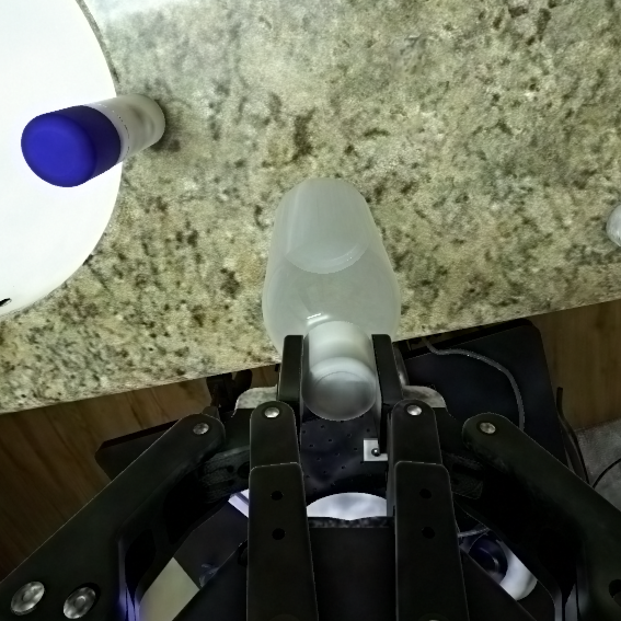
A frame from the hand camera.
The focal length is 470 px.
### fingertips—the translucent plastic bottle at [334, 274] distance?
From the fingertips, the distance to the translucent plastic bottle at [334, 274] comes to 3.0 centimetres.

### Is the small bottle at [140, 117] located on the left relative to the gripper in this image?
Yes

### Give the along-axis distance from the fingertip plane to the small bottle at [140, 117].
Along where the gripper points, the separation between its tips and the small bottle at [140, 117] is 16.0 centimetres.

